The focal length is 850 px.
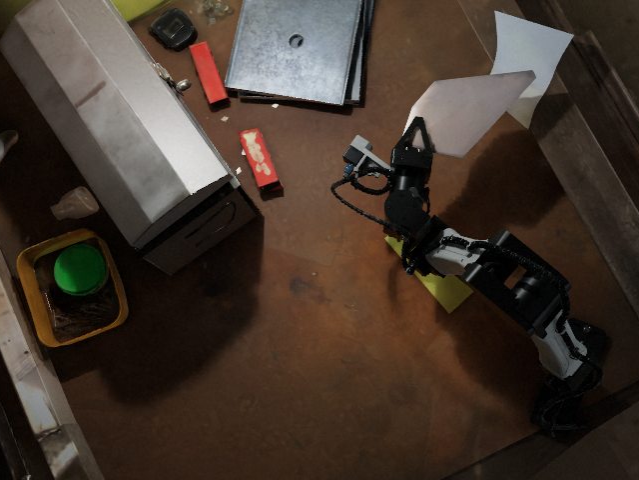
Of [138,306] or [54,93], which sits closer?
[54,93]

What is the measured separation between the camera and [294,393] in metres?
1.531

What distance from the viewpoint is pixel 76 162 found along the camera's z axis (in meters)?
1.417

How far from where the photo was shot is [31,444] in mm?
1564

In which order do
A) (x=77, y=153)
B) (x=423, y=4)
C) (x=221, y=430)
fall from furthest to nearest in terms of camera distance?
(x=423, y=4), (x=221, y=430), (x=77, y=153)

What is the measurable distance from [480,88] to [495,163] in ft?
0.629

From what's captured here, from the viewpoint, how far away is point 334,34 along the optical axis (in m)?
1.635

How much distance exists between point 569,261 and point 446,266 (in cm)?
33.8

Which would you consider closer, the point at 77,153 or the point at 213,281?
the point at 77,153

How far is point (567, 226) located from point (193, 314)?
27.81 inches

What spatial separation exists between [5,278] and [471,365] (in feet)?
2.829

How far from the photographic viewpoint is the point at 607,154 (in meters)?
1.558

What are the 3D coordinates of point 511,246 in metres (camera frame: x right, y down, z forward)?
(0.262, 0.009, 1.154)

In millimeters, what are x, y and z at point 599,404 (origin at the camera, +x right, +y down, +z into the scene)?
(489, 287, 1472)

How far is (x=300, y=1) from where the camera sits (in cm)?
165.8

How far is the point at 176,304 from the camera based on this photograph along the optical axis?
158.9cm

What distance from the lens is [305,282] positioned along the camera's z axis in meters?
1.571
